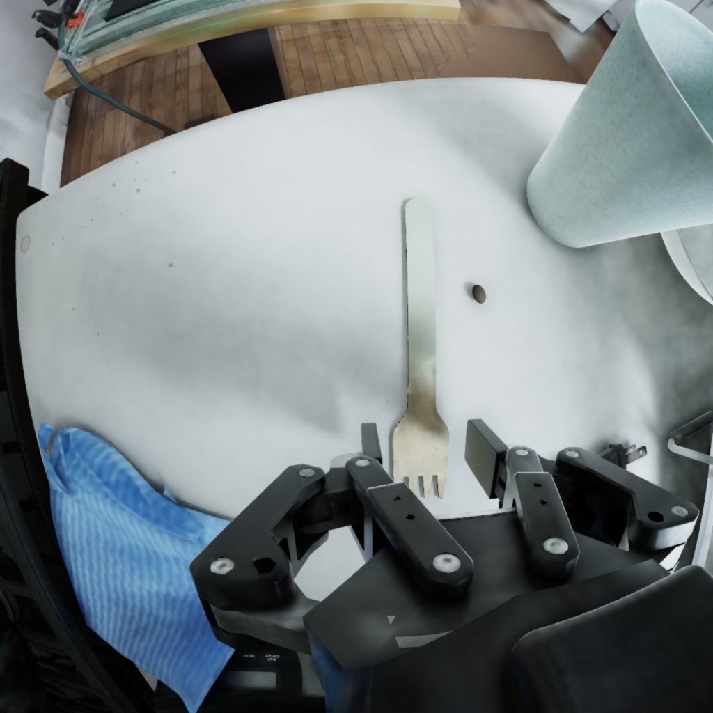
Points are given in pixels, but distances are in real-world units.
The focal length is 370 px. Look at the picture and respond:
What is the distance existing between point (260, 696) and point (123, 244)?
270mm

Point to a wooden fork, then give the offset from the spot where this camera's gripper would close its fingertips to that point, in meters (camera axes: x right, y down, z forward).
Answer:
(418, 425), offset (0.001, -0.004, 0.013)

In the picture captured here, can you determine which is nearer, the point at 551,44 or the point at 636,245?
the point at 636,245

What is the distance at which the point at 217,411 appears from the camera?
0.183m

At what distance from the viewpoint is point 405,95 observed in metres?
0.182

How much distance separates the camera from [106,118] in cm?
108.3

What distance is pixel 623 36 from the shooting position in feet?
0.207

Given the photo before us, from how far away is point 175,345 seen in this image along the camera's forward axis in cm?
18.2

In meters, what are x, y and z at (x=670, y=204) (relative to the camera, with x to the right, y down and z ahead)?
(0.110, -0.054, 0.089)

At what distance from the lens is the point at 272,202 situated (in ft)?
0.598

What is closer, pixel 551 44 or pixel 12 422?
pixel 12 422

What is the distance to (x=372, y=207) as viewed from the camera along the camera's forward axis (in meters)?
0.183

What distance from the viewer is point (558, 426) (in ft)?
0.608

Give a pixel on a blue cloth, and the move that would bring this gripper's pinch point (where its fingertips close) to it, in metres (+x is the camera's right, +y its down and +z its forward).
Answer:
(150, 537), offset (-0.148, 0.064, 0.003)

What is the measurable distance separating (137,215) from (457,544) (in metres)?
0.225

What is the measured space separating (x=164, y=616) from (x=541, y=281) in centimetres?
30.6

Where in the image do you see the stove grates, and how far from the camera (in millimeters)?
(24, 556), 150 millimeters

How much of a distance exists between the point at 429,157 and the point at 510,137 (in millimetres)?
57

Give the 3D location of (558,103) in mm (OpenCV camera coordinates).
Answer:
(137, -172, 183)

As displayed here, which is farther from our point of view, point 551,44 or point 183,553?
point 551,44
